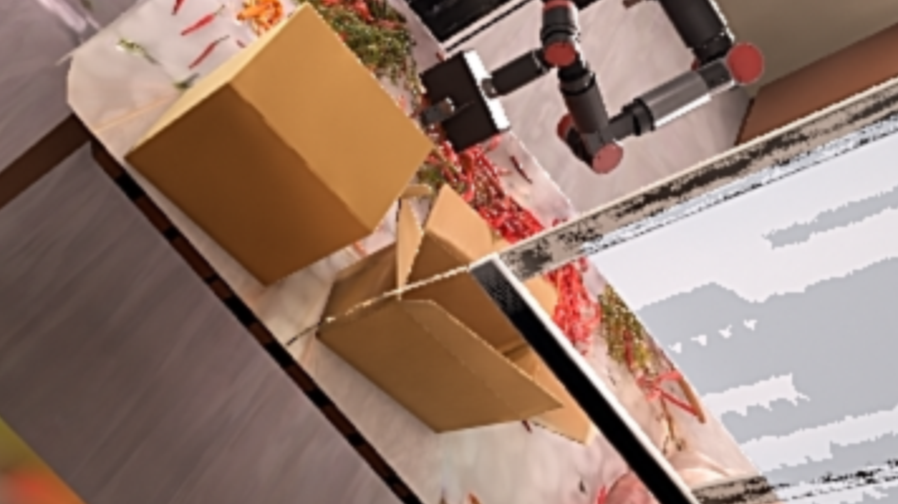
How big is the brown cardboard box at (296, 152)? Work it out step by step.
Real size: about 31.4 cm
Endpoints: (204, 234), (378, 80)
Apparent size = sqrt((378 - 204)^2 + (234 - 80)^2) = 232 px
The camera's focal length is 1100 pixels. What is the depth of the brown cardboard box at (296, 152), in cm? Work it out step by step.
Distance = focal length * real size / apparent size = 1100 * 31.4 / 232 = 148.9 cm
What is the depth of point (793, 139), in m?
1.014
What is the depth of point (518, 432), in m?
1.757
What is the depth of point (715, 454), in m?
2.117
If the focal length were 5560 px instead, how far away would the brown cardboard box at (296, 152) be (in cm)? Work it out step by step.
Distance = focal length * real size / apparent size = 5560 * 31.4 / 232 = 752.5 cm
